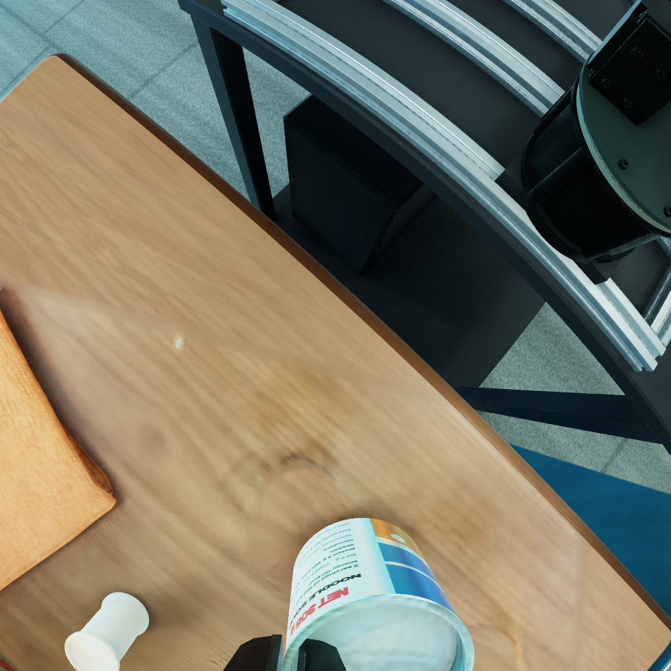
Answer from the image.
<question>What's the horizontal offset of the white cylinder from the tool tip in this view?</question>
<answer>left by 9.3 cm</answer>
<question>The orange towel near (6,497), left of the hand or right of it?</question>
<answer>left</answer>
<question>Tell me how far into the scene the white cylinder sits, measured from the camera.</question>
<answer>around 16.1 cm</answer>
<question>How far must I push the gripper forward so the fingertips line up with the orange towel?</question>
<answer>around 7.3 cm</answer>
